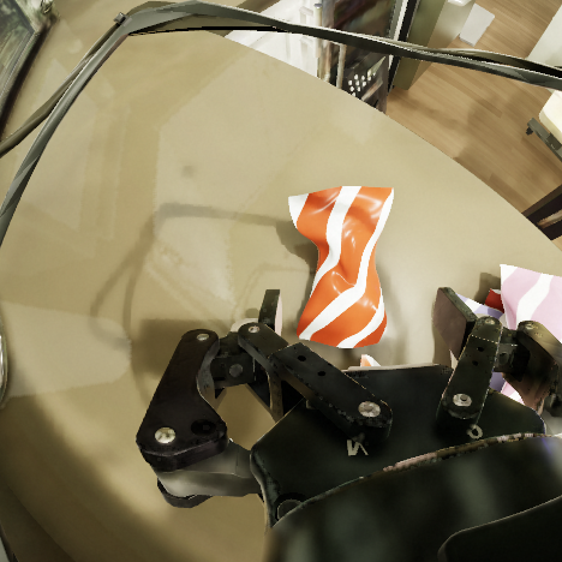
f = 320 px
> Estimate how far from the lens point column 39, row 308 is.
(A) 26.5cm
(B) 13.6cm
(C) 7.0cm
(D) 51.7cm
A
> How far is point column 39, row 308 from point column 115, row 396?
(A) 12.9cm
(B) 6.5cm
A
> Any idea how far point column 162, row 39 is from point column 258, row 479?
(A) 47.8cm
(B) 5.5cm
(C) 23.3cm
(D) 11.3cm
A
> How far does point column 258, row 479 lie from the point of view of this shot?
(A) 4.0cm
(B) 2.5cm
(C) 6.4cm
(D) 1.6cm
C
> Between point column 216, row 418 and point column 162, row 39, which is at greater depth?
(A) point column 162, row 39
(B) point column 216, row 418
A
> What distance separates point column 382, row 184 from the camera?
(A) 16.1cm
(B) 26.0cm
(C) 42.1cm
B
